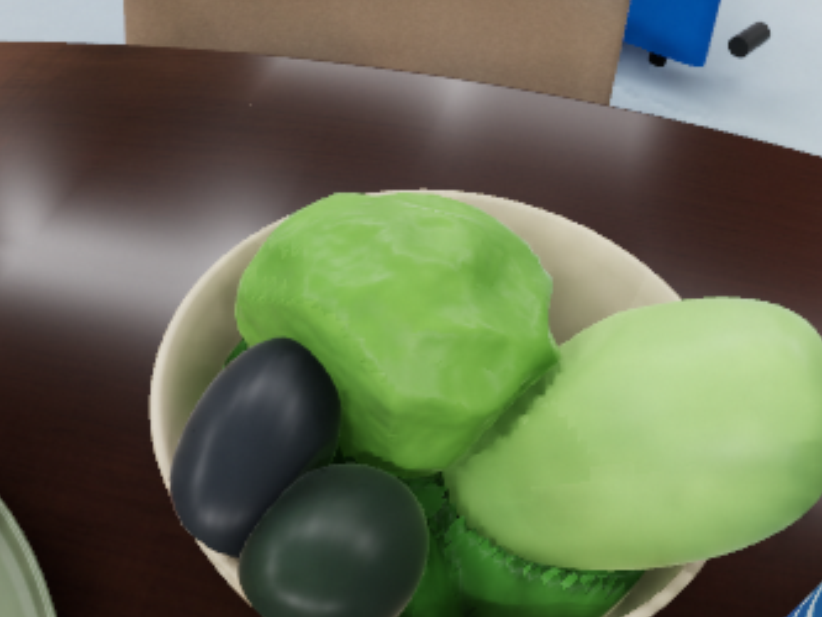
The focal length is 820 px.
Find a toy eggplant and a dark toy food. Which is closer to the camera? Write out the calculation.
Toy eggplant: pixel (265, 415), depth ≈ 19.7 cm
Dark toy food: pixel (351, 536), depth ≈ 17.5 cm
Depths: 17.5 < 19.7
Closer to the camera: dark toy food
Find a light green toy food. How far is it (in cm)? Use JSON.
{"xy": [714, 452], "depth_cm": 16.1}
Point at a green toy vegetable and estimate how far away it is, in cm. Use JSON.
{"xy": [418, 307], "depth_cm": 19.8}
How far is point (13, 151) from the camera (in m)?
0.417
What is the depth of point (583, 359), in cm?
20.0
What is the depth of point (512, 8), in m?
0.714
